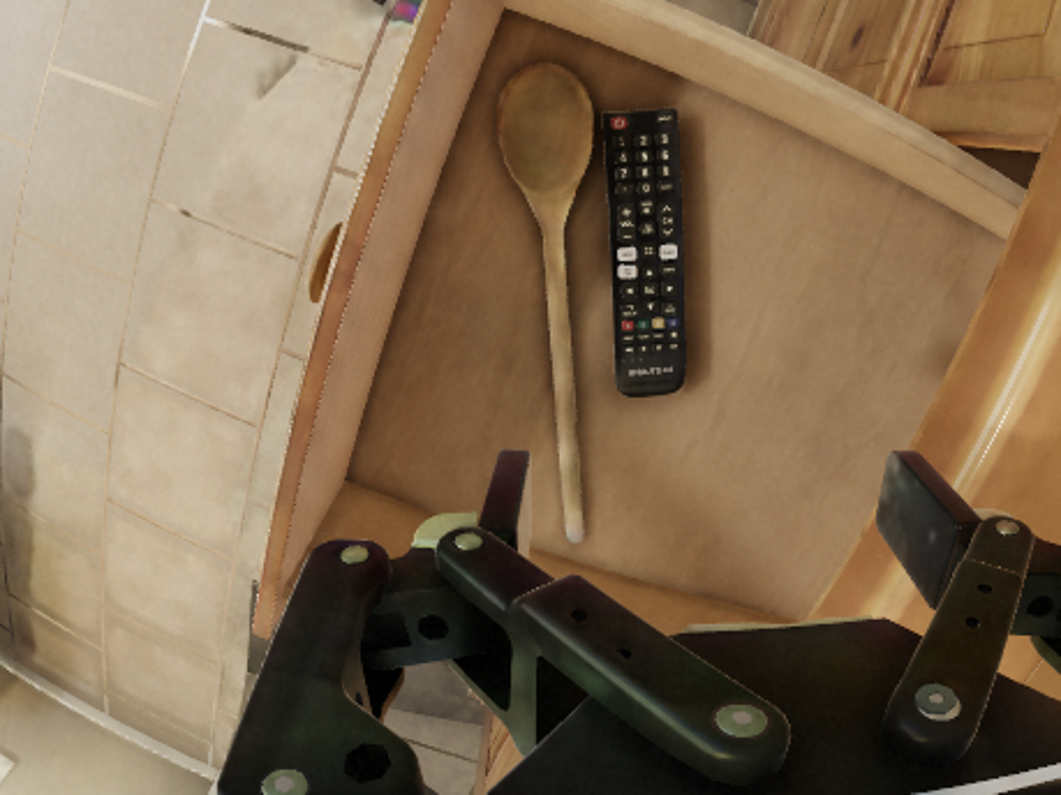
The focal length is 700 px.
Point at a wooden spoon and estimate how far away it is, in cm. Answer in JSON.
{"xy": [551, 167], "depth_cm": 39.5}
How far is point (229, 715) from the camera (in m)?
1.30
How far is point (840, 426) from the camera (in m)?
0.46
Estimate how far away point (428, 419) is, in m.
0.45
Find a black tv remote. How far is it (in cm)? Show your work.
Location: (634, 162)
Edges: (639, 111), (654, 396)
Span in the image = sqrt((654 - 639)^2 + (396 - 111)^2) = 285 px
Physical span: about 16.8 cm
Distance = focal length * physical span / span in the image = 700 * 16.8 / 285 = 41.3 cm
